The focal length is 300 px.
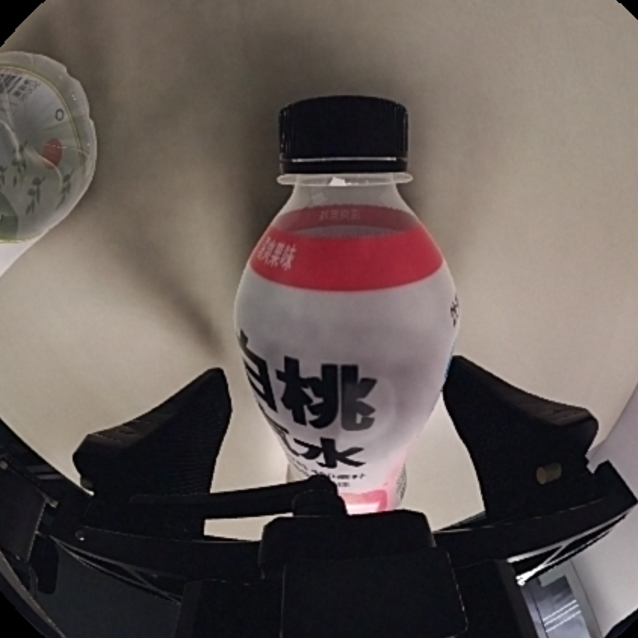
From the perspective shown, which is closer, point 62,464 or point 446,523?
point 62,464

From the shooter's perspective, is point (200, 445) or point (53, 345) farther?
point (53, 345)

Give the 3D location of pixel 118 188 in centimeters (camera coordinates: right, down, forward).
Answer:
(-7.9, -5.1, 8.9)

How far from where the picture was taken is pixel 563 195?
105 mm

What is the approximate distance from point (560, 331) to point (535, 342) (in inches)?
0.96

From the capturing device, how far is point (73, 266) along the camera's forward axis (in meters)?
0.102

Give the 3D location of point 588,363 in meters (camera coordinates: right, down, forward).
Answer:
(0.240, 0.040, 0.182)

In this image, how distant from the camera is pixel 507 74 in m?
0.075

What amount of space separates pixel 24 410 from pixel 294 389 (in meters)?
0.258

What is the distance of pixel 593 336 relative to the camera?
0.164 m

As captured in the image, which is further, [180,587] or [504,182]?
[504,182]

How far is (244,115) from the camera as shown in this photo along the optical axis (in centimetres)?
8.3

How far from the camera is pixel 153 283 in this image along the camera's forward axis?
0.112m

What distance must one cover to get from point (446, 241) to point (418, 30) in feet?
0.295

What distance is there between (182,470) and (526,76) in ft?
0.665

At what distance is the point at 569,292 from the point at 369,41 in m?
0.175

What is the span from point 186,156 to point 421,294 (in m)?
0.092

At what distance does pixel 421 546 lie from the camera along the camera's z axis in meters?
0.025

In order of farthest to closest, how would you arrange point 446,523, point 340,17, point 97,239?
point 446,523, point 97,239, point 340,17

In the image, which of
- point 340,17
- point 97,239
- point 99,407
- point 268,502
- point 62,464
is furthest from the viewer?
point 62,464

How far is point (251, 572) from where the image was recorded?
3.1cm

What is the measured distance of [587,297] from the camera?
14.2 cm

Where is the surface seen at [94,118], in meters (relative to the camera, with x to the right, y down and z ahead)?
(-0.088, -0.077, 0.072)
